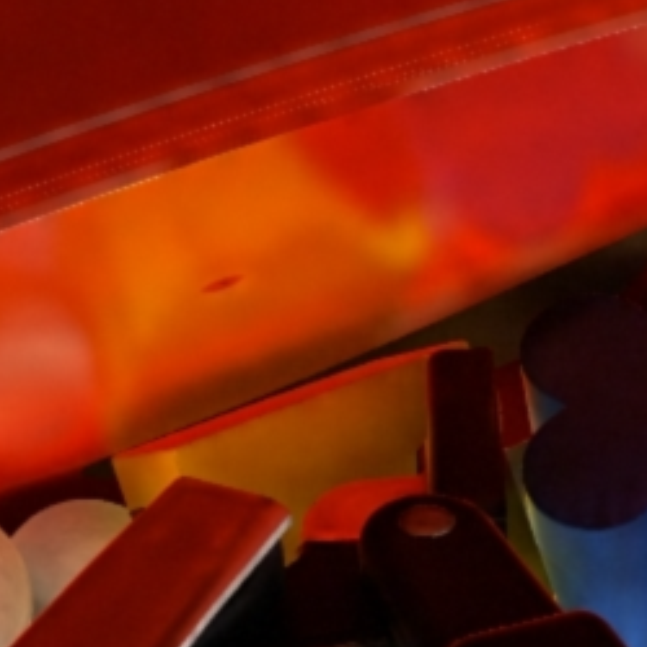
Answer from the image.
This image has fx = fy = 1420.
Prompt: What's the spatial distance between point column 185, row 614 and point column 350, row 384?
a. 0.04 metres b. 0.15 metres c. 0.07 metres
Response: c

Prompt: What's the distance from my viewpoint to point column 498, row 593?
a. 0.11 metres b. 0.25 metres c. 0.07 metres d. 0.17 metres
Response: a

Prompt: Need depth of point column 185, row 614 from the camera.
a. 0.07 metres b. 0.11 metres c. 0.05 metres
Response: b

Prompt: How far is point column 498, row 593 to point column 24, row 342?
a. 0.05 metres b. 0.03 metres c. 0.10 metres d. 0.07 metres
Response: a

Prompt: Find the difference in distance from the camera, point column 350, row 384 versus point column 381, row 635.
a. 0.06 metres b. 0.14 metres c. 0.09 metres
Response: a

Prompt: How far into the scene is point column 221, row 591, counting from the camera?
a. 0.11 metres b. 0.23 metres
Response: a

